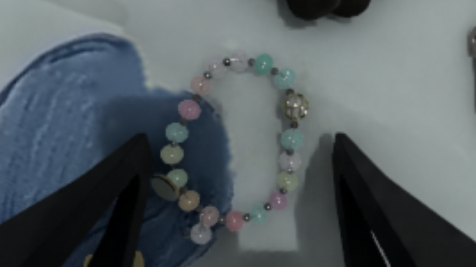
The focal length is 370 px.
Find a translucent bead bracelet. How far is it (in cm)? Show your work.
Position in the image: (161, 182)
Endpoints: (191, 238), (276, 67)
Size in the image = √((276 − 191)² + (238 − 67)²) = 191 px
True size ≈ 7.4 cm
Depth = focal length × true size ÷ size in the image = 370 × 7.4 ÷ 191 = 14.3 cm
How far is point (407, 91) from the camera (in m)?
0.14
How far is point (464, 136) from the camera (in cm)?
14.7
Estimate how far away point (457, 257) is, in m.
0.07
